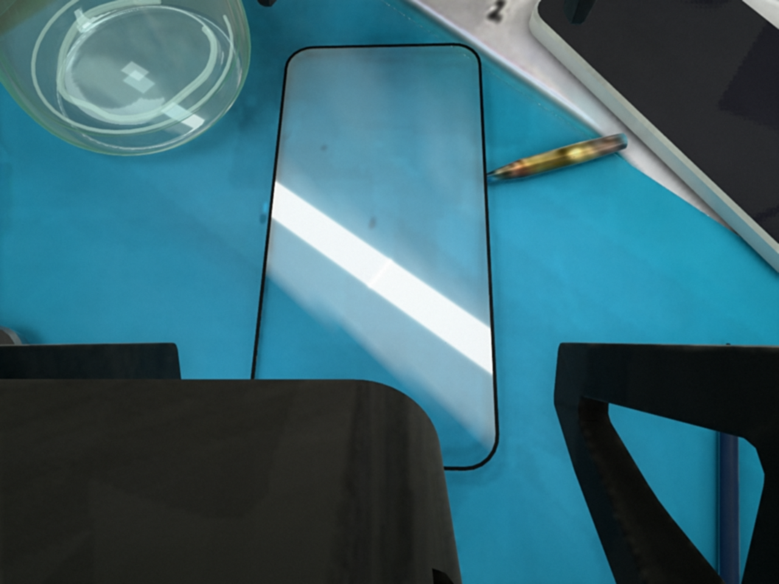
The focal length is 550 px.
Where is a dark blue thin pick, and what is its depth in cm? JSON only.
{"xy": [725, 566], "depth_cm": 14.2}
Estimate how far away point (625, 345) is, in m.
0.085
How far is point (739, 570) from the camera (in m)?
0.142
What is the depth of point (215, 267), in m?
0.174
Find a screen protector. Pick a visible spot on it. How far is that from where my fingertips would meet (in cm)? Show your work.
Where the fingertips would meet: at (368, 372), depth ≈ 11.8 cm
Screen protector: at (387, 289), depth ≈ 16.7 cm
Forward = object depth − fingertip depth = 16.7 − 11.8 = 4.9 cm
Right of the fingertips ≈ 0.4 cm
Down from the fingertips ≈ -1.8 cm
Straight-line distance = √(forward² + right² + down²) = √(4.9² + 0.4² + (-1.8)²) = 5.2 cm
